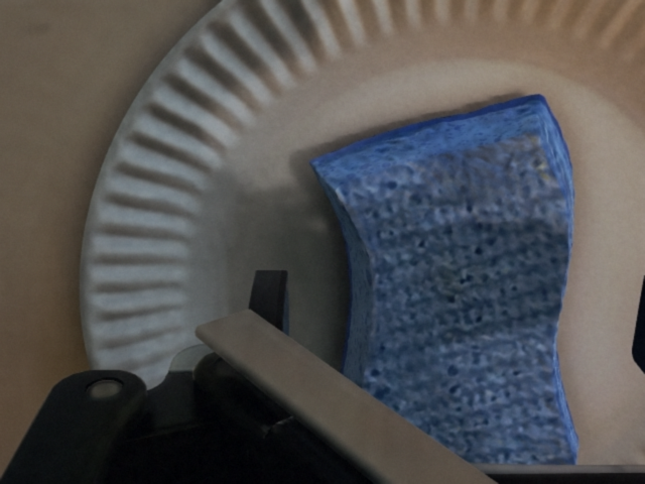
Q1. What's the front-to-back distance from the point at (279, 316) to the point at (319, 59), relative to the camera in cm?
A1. Approx. 6.6 centimeters

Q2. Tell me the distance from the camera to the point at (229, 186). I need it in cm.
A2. Approx. 21.8 centimeters

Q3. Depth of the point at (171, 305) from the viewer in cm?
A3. Approx. 22.5 centimeters

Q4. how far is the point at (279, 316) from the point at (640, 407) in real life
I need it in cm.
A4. Approx. 16.0 centimeters

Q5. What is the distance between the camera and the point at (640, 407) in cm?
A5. Approx. 24.5 centimeters

